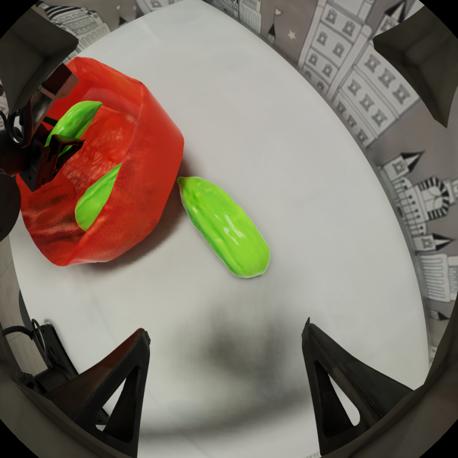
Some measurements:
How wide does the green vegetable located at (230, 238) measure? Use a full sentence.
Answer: The breadth of the green vegetable located at (230, 238) is about 4.4 cm.
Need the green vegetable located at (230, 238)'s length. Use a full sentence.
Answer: In real life, the green vegetable located at (230, 238) is about 11.7 cm long.
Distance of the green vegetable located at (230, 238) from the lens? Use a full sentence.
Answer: The green vegetable located at (230, 238) has a depth from the camera of 17.3 cm.
